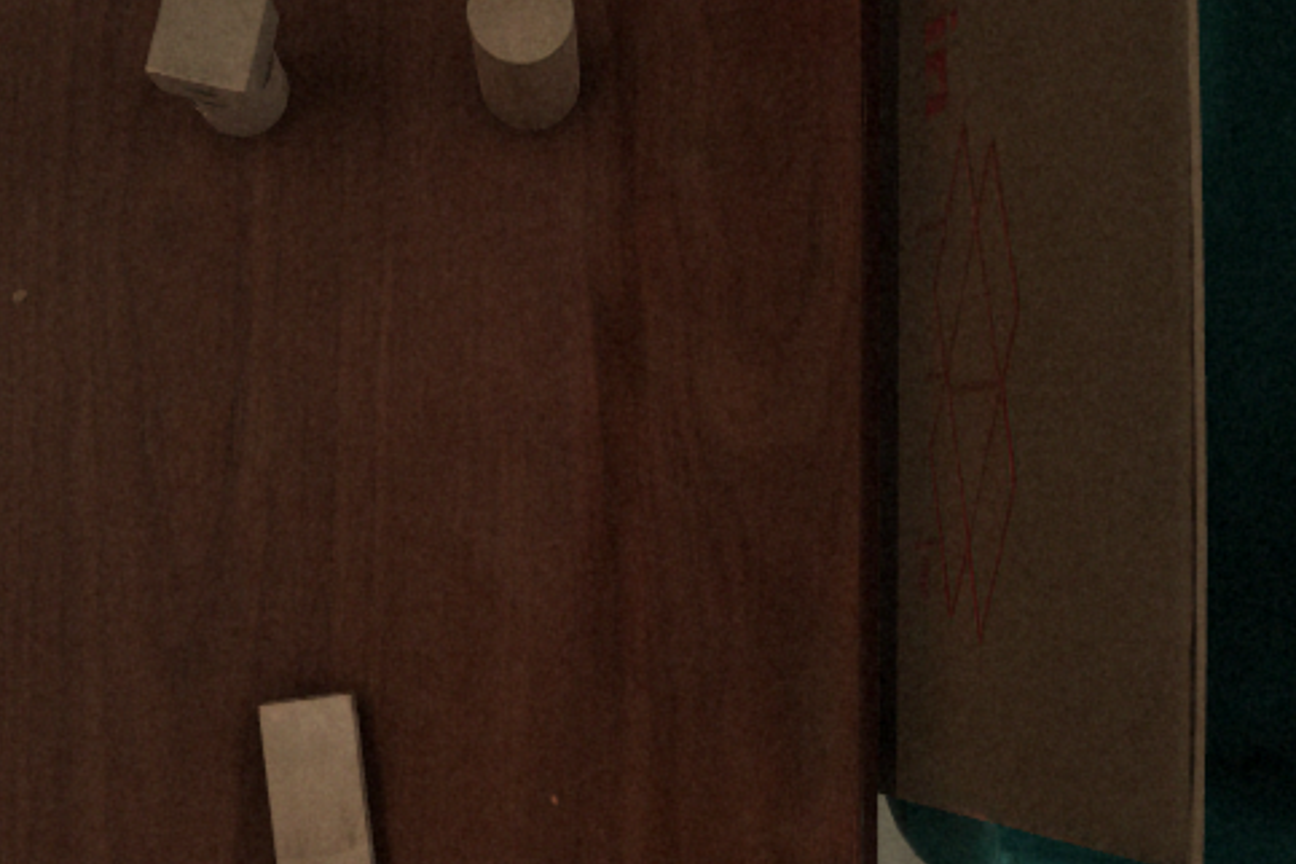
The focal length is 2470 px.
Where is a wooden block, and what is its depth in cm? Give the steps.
Position in the image: (326, 755)
Endpoints: (268, 803), (367, 791)
Size in pixels = √((367 − 268)² + (803 − 791)²) = 100 px
Actual size ≈ 3.0 cm
Depth = focal length × actual size / size in pixels = 2470 × 3.0 / 100 = 74.1 cm
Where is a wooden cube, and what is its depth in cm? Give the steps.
Position in the image: (224, 57)
Endpoints: (153, 29), (270, 55)
Size in pixels = √((270 − 153)² + (55 − 29)²) = 120 px
Actual size ≈ 3.5 cm
Depth = focal length × actual size / size in pixels = 2470 × 3.5 / 120 = 72.0 cm
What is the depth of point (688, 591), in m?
0.770
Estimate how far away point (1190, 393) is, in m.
0.627
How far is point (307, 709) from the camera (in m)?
0.746
